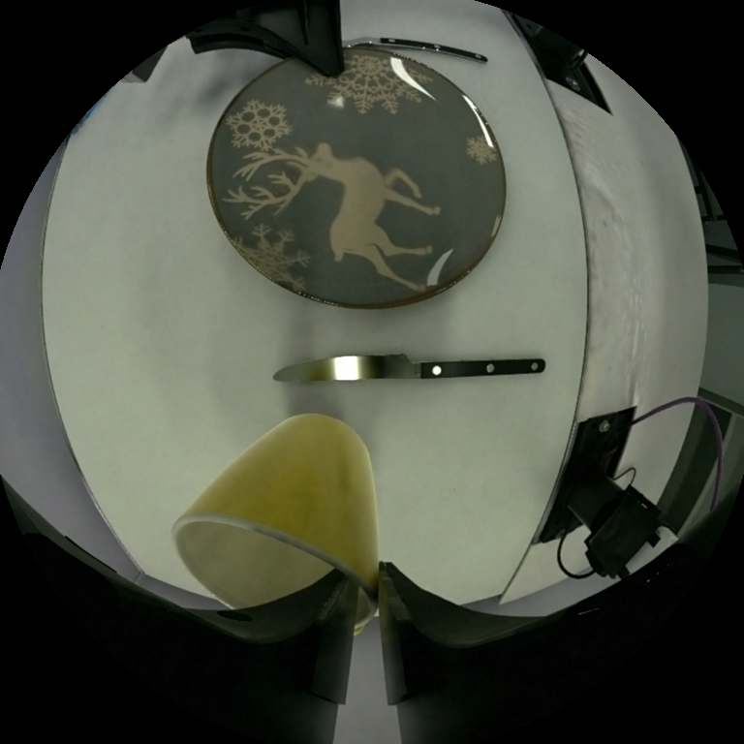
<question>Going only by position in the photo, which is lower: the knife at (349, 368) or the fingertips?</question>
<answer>The fingertips</answer>
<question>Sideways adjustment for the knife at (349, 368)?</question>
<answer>0.6 inches left</answer>
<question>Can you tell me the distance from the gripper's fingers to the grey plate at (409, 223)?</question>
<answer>About 7.8 inches</answer>
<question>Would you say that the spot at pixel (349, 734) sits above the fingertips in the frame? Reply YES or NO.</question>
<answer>NO</answer>
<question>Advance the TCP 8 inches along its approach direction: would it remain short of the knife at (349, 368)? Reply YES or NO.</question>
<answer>NO</answer>
